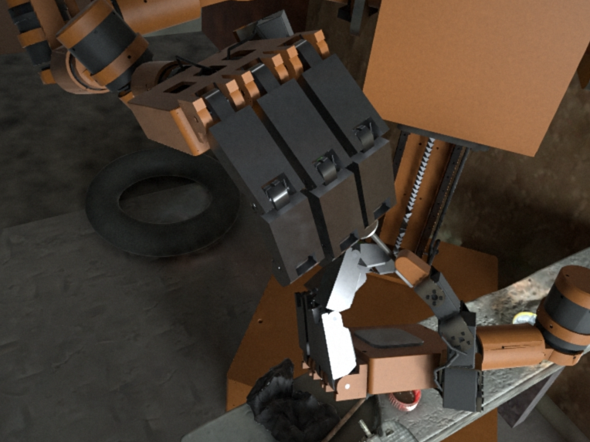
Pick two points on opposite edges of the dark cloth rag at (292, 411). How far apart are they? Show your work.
True size ≈ 12.5 cm
Endpoints: (261, 377), (319, 441)
Size in pixels = √((319 - 261)² + (441 - 377)²) = 86 px
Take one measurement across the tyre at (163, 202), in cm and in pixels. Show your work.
True size ≈ 52.0 cm
Endpoints: (84, 202), (240, 202)
Size in pixels = 240 - 84 = 156 px
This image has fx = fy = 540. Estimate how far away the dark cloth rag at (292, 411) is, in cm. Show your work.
Depth = focal length · true size / size in pixels = 540 · 12.5 / 86 = 78.5 cm
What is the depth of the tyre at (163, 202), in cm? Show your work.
Depth = focal length · true size / size in pixels = 540 · 52.0 / 156 = 180.0 cm
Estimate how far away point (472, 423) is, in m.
1.142
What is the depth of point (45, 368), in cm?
144.5
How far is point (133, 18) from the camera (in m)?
0.829
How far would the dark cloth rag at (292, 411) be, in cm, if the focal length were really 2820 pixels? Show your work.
Depth = focal length · true size / size in pixels = 2820 · 12.5 / 86 = 409.9 cm
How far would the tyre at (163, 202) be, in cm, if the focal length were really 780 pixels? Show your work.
Depth = focal length · true size / size in pixels = 780 · 52.0 / 156 = 260.0 cm
